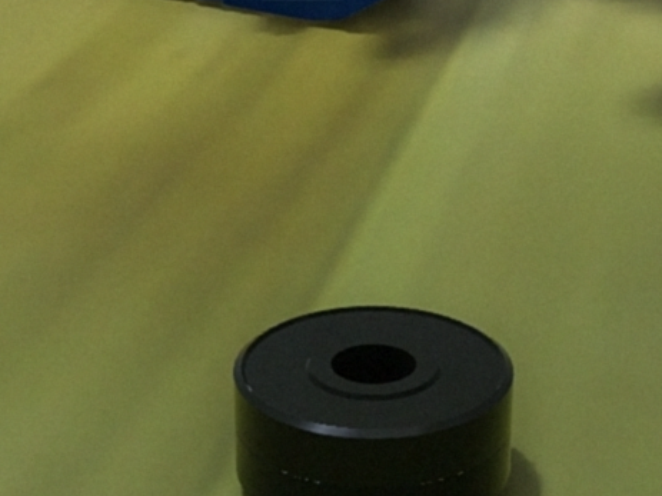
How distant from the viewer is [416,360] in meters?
0.185

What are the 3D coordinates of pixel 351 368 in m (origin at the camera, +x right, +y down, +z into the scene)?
(0.002, 0.012, 0.189)

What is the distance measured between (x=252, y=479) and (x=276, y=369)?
11 mm

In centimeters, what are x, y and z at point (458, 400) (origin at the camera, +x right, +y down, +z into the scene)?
(1.2, 1.4, 17.9)

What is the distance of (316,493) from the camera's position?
0.578ft

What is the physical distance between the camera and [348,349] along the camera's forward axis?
0.188 m

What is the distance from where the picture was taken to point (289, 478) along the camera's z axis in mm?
177

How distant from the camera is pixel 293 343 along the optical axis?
0.189 m

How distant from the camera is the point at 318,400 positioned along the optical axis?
0.179 metres

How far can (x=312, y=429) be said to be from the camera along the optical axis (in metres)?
0.174

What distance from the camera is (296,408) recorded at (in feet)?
0.583

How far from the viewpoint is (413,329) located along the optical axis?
0.630 feet

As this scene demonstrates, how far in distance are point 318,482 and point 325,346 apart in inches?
0.67

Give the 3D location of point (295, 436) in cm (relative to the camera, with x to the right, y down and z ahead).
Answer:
(-0.3, 1.7, 17.5)

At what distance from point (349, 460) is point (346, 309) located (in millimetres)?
26

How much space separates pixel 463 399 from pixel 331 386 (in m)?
0.012
